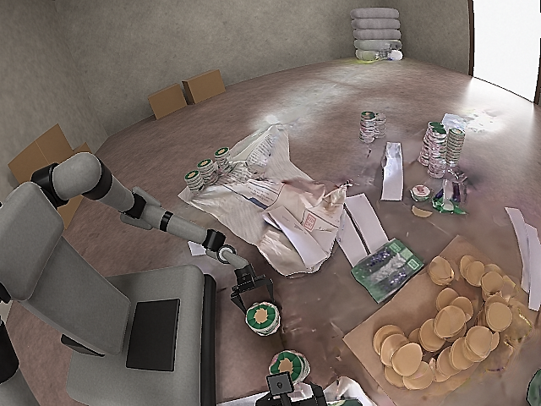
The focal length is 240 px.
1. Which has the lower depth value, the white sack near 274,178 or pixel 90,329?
Pixel 90,329 is closer to the camera.
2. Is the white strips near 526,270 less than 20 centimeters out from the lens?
Nope
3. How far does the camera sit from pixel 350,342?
Somewhere near 56.1 centimeters.
